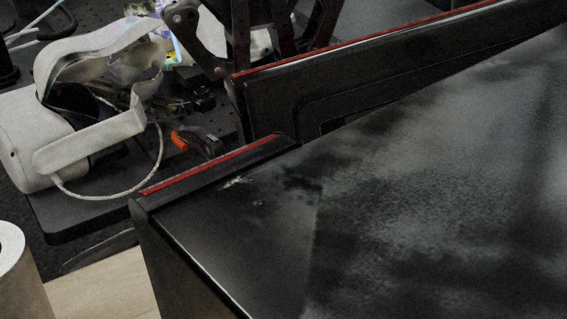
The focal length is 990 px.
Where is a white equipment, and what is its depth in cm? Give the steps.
Location: (45, 134)
Edges: (64, 38), (106, 163)
Size in the image = sqrt((106 - 64)^2 + (163 - 38)^2) = 132 px
True size: about 15.3 cm
Depth = focal length * true size / size in the image = 990 * 15.3 / 132 = 114.8 cm
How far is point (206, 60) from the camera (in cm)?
68.9
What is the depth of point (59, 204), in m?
1.084
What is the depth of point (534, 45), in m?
0.639
